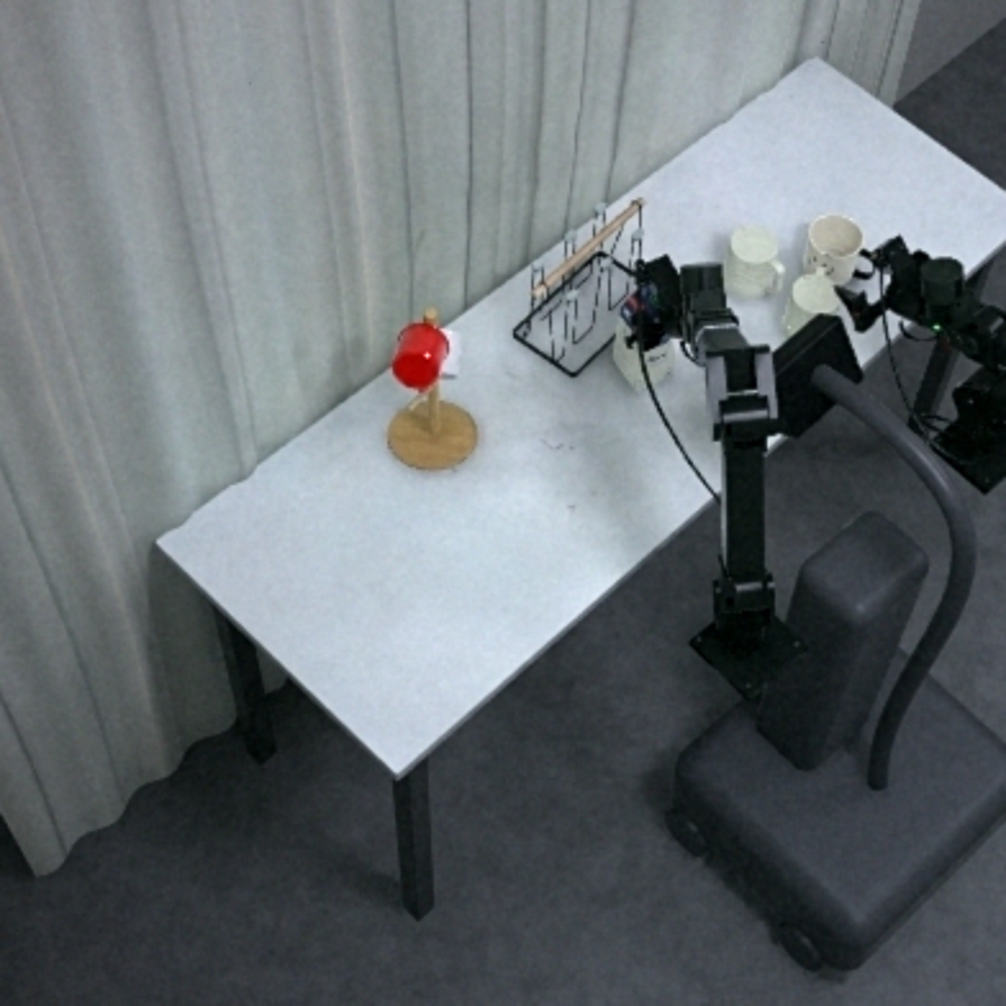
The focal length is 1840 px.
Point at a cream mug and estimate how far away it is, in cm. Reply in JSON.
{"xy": [760, 257], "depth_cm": 298.3}
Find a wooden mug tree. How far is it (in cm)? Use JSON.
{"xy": [429, 427], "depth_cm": 280.3}
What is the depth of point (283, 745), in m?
3.313
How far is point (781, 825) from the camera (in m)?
3.070
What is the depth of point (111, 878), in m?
3.145
